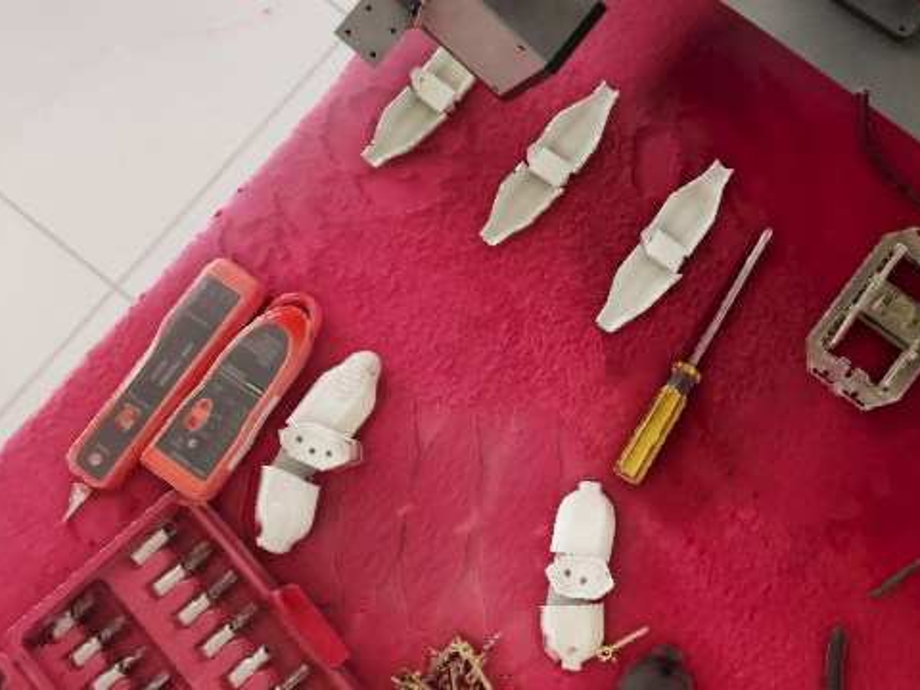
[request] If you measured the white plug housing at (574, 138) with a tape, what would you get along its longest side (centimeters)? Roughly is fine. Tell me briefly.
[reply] 13 centimeters end to end.
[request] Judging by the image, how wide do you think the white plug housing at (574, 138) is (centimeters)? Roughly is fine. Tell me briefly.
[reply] About 3 centimeters across.
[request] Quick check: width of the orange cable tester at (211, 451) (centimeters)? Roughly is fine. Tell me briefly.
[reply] Somewhere near 4 centimeters.
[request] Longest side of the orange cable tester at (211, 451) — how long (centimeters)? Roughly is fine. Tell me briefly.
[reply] My estimate is 13 centimeters.
